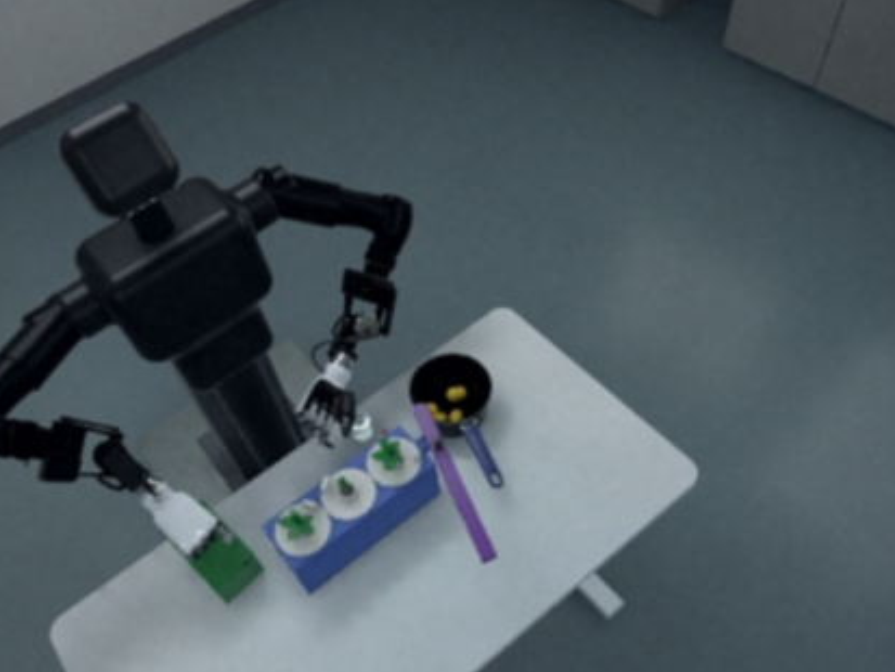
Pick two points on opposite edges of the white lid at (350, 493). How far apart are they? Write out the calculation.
True size ≈ 10.3 cm
Edges: (323, 507), (372, 482)
Apparent size = √((372 - 323)² + (507 - 482)²) = 55 px
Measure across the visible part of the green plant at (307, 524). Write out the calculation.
True size ≈ 10.3 cm
Edges: (282, 550), (322, 509)
Apparent size = √((322 - 282)² + (550 - 509)²) = 57 px
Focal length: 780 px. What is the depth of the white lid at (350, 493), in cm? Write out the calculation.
Distance from the camera = focal length × true size / apparent size = 780 × 10.3 / 55 = 146.1 cm
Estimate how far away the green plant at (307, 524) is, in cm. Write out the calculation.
Distance from the camera = focal length × true size / apparent size = 780 × 10.3 / 57 = 140.9 cm
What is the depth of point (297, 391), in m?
2.667
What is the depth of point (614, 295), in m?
2.750
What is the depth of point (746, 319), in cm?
262.0
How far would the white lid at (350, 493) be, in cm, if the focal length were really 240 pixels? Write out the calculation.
Distance from the camera = focal length × true size / apparent size = 240 × 10.3 / 55 = 44.9 cm
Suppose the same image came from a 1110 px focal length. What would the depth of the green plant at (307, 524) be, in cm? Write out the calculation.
Distance from the camera = focal length × true size / apparent size = 1110 × 10.3 / 57 = 200.6 cm
